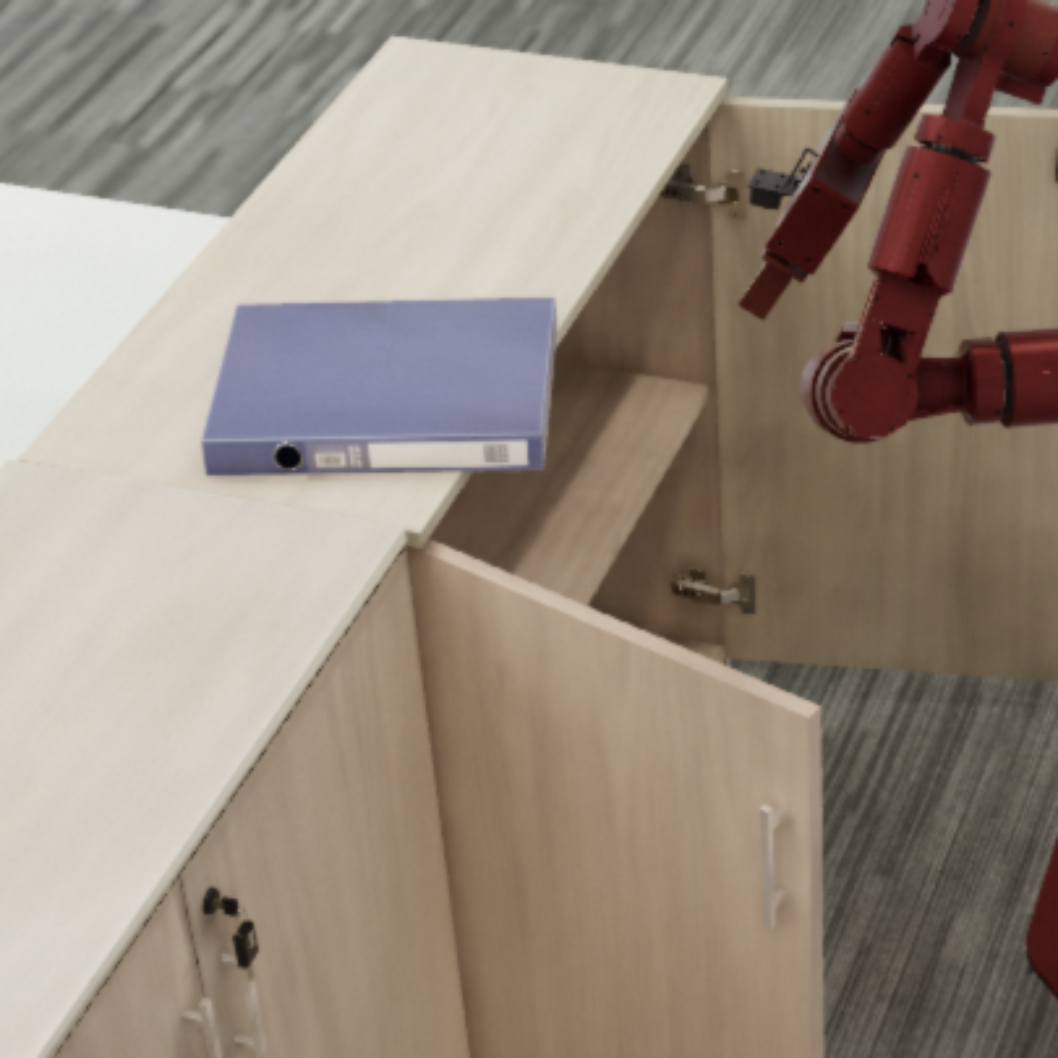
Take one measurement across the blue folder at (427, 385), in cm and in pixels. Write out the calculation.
Real span ≈ 31.8 cm
Opposite edges: (214, 389), (550, 383)
Apparent span = √((550 - 214)² + (389 - 383)²) = 336 px
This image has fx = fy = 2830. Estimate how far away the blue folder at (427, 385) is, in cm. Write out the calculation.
Depth = focal length × real span / apparent span = 2830 × 31.8 / 336 = 267.8 cm
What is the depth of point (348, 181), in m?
3.04
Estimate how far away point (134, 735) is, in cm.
232.9
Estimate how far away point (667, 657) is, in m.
2.41
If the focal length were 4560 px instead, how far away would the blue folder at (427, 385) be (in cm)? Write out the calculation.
Depth = focal length × real span / apparent span = 4560 × 31.8 / 336 = 431.6 cm
